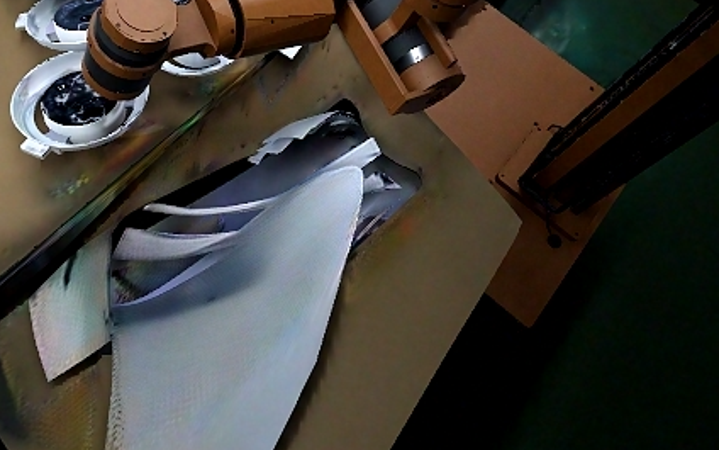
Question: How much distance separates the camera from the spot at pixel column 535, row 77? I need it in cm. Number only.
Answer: 144

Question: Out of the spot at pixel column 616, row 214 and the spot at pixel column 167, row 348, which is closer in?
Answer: spot at pixel column 167, row 348

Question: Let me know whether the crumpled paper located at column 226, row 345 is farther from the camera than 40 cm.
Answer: Yes.

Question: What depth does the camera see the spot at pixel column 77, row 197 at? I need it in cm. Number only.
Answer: 66

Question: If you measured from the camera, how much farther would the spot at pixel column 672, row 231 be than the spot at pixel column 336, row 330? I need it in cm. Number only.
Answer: 102

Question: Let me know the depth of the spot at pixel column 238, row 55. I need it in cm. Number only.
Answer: 61

